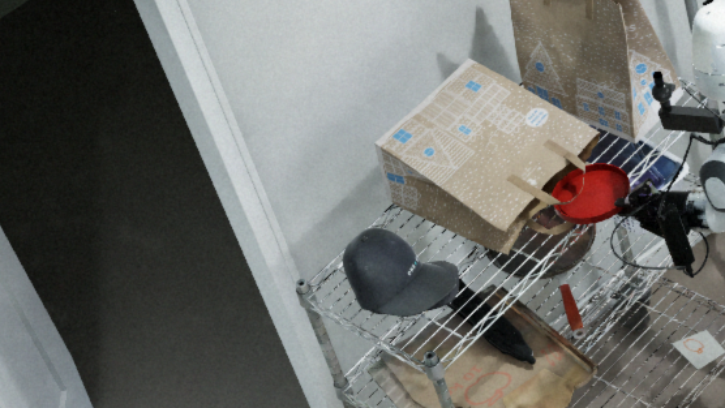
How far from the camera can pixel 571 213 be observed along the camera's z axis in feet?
14.595

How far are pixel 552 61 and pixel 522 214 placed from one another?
1.217 feet

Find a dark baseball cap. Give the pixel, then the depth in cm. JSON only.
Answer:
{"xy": [406, 290], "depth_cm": 441.3}

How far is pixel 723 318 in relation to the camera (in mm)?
5563

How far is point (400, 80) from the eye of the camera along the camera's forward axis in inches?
192.03

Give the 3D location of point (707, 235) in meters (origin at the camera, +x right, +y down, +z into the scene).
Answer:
(0.906, 0.082, 5.775)

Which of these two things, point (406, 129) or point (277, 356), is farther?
point (277, 356)

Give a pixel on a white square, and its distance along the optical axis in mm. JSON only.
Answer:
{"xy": [703, 342], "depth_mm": 5195}

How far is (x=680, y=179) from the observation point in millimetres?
4818

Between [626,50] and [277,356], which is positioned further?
[277,356]

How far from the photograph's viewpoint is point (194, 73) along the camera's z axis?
4.515m

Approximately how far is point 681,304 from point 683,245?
1393 millimetres

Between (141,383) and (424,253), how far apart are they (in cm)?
111.9

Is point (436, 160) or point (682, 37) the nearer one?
point (436, 160)

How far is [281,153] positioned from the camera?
477.4 cm

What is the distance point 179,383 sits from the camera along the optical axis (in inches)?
232.50

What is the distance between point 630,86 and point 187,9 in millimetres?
933

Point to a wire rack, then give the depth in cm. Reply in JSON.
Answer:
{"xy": [638, 320], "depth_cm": 556.2}

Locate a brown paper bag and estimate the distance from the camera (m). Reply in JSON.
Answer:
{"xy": [472, 162], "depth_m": 4.530}

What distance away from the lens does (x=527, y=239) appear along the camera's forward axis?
4.953m

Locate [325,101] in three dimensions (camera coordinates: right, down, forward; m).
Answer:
(-0.081, -0.224, 4.776)
